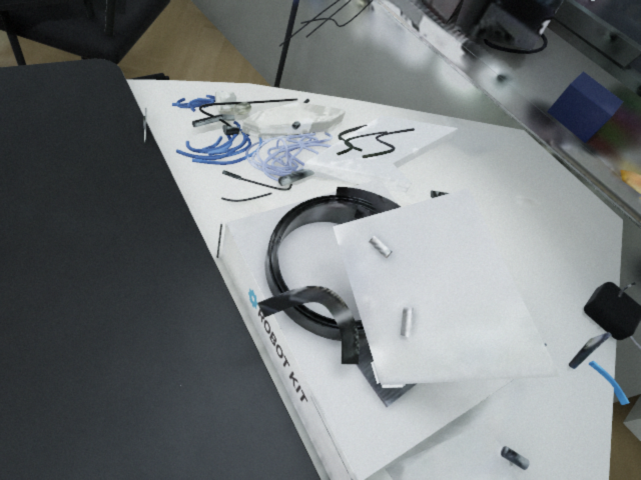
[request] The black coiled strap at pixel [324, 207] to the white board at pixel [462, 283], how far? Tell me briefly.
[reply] About 26.6 centimeters.
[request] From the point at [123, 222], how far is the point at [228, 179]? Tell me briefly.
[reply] Roughly 22.7 centimeters.
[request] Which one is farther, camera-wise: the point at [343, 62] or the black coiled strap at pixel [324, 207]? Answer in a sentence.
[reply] The point at [343, 62], it's more distant.
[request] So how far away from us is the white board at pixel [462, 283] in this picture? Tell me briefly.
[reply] Estimated at 55.3 centimeters.
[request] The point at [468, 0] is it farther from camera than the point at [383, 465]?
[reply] yes
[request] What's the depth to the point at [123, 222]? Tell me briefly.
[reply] About 76.4 centimeters.
